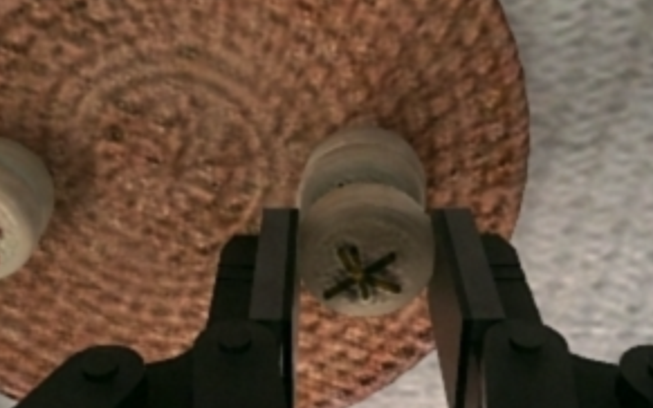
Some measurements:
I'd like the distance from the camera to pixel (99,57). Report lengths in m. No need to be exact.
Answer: 0.19 m
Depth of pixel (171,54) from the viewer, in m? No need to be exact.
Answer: 0.19 m
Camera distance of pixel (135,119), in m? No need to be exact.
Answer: 0.20 m
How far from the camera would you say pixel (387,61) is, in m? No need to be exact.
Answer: 0.19 m
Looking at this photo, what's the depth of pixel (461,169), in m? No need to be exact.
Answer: 0.20 m
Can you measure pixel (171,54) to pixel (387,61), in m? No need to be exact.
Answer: 0.04 m
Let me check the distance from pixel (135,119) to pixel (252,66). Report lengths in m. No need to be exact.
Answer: 0.03 m
